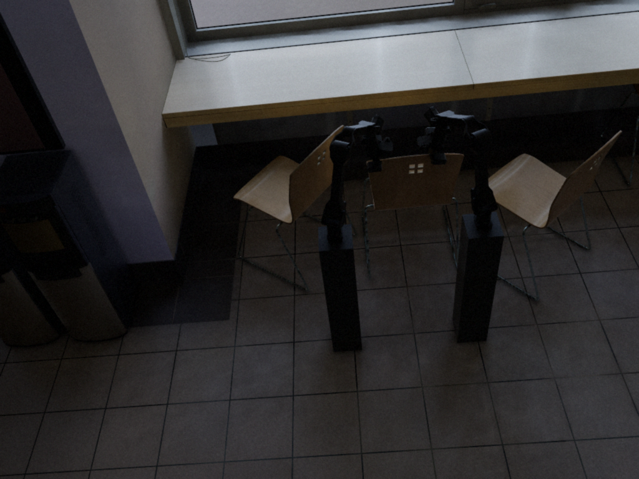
Which is closer to the camera if you compare the spot at pixel (x=601, y=227) and the wooden chair located at (x=400, y=181)?
Options: the spot at pixel (x=601, y=227) | the wooden chair located at (x=400, y=181)
=> the wooden chair located at (x=400, y=181)
Work out how far the spot at pixel (x=207, y=234) is from the camera's viewpoint.
Options: 17 feet | 12 feet
=> 12 feet
I'd like the distance from the camera to the spot at pixel (x=153, y=181).
Options: 10 feet | 94 feet | 45 feet | 21 feet
=> 10 feet
